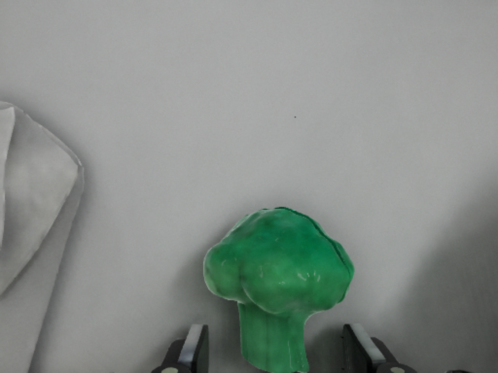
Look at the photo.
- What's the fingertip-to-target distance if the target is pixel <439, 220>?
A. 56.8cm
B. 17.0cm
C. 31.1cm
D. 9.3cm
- D
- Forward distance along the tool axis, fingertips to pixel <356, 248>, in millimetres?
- 11mm
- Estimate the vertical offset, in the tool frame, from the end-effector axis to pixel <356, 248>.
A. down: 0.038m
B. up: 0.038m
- B
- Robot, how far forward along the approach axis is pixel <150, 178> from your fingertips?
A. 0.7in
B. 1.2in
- A
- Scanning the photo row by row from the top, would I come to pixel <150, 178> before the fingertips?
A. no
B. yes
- B
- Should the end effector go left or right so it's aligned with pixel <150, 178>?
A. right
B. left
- B
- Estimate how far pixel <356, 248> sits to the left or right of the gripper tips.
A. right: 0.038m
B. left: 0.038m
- A
